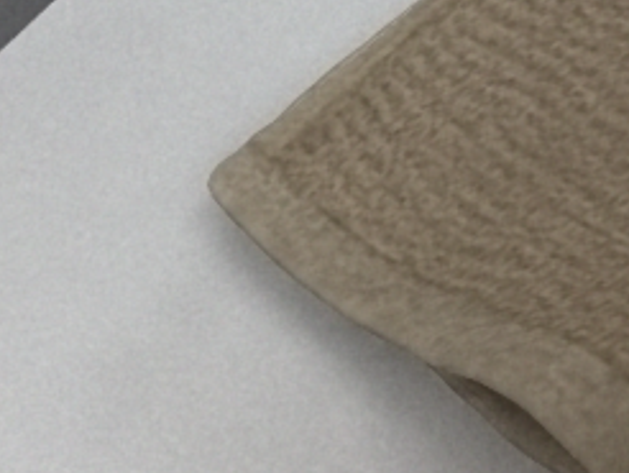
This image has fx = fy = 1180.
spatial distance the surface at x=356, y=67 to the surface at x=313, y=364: 8.3 centimeters.
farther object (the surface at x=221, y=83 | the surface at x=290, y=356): The surface at x=221, y=83.
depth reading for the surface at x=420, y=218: 28.4 centimeters.
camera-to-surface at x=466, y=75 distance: 30.4 centimeters.
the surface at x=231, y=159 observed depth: 31.0 centimeters.
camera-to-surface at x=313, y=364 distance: 28.4 centimeters.
